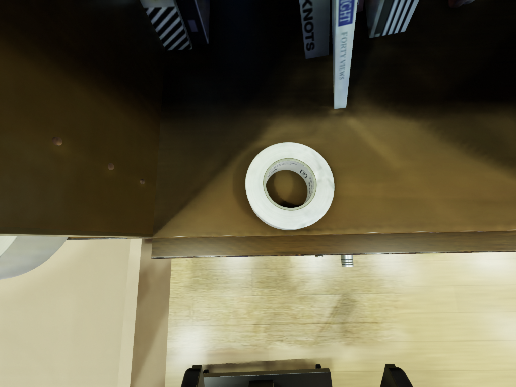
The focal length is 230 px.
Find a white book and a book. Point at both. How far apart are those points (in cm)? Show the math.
White book: pixel (345, 21), depth: about 11.0 cm
Book: pixel (316, 24), depth: about 16.2 cm
Gap in the image plane: about 3.6 cm
Depth gap = 16.2 - 11.0 = 5.2 cm
Total distance = sqrt(gap in the image plane^2 + depth gap^2) = sqrt(3.6^2 + 5.2^2) = 6.3 cm
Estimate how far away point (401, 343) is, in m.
1.114
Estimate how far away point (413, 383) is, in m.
1.079
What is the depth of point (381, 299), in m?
1.157
